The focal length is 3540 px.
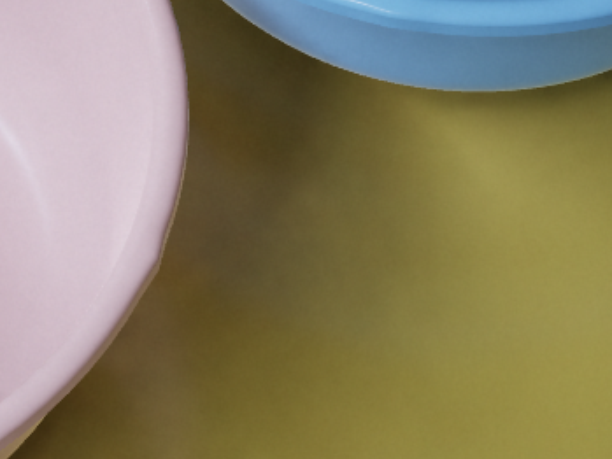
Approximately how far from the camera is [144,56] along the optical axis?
1297 mm

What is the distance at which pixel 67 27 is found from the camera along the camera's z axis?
1.370 m

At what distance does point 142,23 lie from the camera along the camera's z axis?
129.8 centimetres

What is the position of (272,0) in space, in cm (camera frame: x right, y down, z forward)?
(-1.3, -8.8, 136.6)

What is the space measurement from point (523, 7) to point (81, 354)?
0.215m

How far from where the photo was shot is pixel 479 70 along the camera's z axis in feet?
4.501

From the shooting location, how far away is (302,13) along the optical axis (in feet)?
4.462

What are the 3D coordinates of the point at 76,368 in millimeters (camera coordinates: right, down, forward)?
(-79, 48, 1220)

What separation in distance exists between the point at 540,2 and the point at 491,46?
0.052 meters

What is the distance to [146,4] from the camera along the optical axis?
4.260ft

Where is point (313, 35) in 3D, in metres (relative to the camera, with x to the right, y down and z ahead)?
(0.003, -0.075, 1.377)

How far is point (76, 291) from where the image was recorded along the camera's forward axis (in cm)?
136.1

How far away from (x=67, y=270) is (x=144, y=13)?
0.124 metres

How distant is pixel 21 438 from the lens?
129.5 centimetres

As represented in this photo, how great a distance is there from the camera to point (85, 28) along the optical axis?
1356 mm

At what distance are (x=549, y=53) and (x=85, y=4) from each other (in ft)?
0.588
